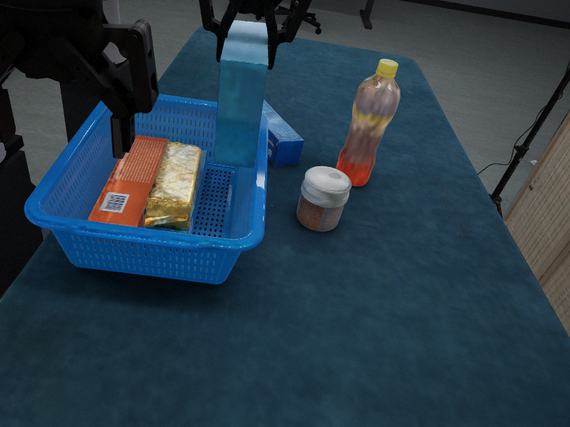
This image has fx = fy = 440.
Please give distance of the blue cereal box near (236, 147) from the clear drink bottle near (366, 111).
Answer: Close to 10.3 inches.
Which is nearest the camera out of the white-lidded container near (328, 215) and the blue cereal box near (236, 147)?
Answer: The blue cereal box is nearer the lens.
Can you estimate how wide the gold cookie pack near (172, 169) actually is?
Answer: Close to 2.4 inches.
